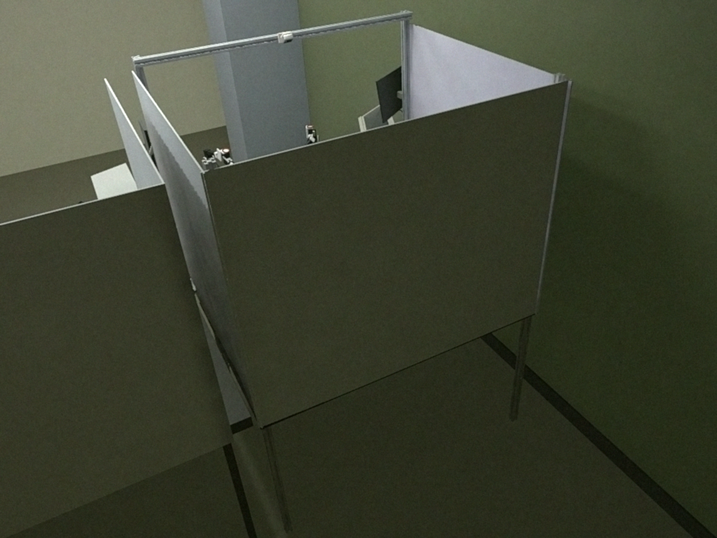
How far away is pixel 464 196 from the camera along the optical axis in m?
2.00

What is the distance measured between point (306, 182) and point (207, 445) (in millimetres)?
969

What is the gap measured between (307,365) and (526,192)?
39.27 inches

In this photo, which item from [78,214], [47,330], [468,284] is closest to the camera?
[78,214]

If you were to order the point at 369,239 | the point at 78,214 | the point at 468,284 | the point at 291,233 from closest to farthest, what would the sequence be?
the point at 78,214 < the point at 291,233 < the point at 369,239 < the point at 468,284

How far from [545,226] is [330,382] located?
3.313 feet

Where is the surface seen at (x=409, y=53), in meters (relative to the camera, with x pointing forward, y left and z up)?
(2.819, -0.242, 1.026)

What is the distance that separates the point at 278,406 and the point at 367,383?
0.36 meters

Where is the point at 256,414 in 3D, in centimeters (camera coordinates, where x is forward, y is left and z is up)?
(205.8, 35.5, -50.6)

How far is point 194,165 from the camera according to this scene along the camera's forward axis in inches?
63.93

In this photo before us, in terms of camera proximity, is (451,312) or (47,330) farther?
(451,312)

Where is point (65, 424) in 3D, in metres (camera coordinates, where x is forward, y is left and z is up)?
(1.697, 0.841, -0.447)

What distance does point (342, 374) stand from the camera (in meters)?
2.15

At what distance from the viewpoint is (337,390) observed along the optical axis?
7.163 ft

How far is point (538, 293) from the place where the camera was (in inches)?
96.81

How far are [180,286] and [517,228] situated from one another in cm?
124.4

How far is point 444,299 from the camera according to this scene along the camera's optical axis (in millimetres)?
2213

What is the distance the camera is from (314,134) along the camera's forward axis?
10.810ft

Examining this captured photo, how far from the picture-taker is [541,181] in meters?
2.14

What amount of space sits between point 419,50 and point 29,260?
1970 mm

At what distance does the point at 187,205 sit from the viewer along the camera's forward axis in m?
2.05

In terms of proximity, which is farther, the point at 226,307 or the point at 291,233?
the point at 226,307

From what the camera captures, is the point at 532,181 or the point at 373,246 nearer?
the point at 373,246
